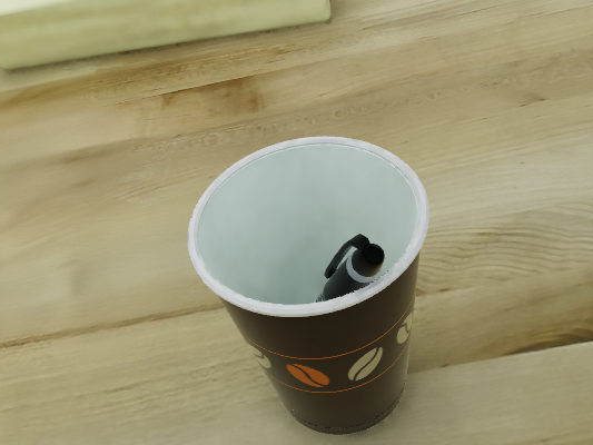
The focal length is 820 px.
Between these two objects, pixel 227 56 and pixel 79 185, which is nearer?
pixel 79 185

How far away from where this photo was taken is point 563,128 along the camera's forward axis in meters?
0.471

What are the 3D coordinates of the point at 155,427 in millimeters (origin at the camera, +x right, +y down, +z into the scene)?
(-65, 94, 377)

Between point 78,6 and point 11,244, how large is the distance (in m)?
0.190

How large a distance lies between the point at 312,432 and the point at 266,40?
0.315 meters

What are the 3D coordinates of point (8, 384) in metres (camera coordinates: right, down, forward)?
(-0.144, 0.081, 0.409)

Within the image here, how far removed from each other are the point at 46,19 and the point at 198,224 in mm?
338

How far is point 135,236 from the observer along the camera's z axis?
468 mm

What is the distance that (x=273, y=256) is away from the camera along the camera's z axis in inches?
14.15

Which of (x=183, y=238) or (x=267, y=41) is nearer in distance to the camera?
(x=183, y=238)

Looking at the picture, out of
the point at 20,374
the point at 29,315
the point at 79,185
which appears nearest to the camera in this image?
the point at 20,374

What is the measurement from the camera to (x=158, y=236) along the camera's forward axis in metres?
0.464

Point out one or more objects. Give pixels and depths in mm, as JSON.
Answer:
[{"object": "brown paper cup", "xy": [235, 234], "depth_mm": 338}]

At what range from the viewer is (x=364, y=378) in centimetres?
32.2

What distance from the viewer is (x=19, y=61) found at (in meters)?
0.607

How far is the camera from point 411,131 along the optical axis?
491 millimetres

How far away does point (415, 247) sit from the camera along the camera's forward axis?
0.929 feet

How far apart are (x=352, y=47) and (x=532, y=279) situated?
0.756ft
